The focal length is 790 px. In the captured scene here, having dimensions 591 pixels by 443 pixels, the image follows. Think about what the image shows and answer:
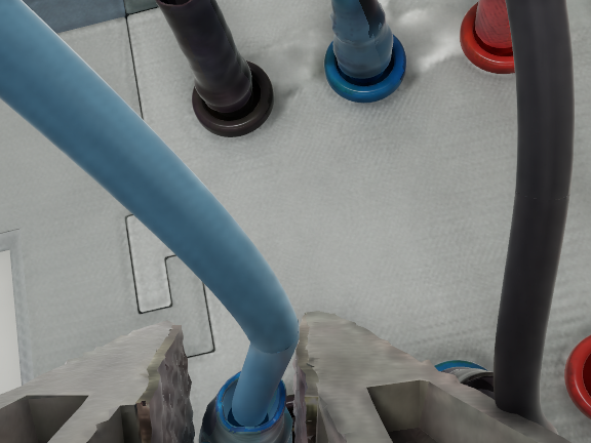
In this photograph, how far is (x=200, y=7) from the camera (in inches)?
4.02

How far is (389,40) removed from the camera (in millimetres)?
121

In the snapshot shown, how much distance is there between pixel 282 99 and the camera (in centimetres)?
13.2

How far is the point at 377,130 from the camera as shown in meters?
0.128

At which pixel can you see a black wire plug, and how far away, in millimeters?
[199, 30], 105 millimeters

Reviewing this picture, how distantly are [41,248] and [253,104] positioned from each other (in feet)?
0.139

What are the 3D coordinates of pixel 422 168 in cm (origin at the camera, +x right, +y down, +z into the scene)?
(2.0, -0.8, 12.6)

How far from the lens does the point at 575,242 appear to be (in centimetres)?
11.9

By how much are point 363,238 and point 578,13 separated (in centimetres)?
5.2

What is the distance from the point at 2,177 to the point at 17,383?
0.114ft

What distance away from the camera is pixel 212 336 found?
0.400 feet

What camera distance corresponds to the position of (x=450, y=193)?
0.124 metres

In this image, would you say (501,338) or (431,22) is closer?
(501,338)

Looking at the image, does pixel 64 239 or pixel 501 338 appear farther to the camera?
pixel 64 239

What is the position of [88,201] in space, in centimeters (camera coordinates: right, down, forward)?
(-3.4, -0.3, 13.0)

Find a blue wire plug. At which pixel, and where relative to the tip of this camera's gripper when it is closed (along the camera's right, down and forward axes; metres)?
[362, 26], offset (0.014, -0.044, 0.037)

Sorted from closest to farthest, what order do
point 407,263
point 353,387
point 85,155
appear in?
point 85,155
point 353,387
point 407,263

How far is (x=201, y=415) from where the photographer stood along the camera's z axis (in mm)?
117
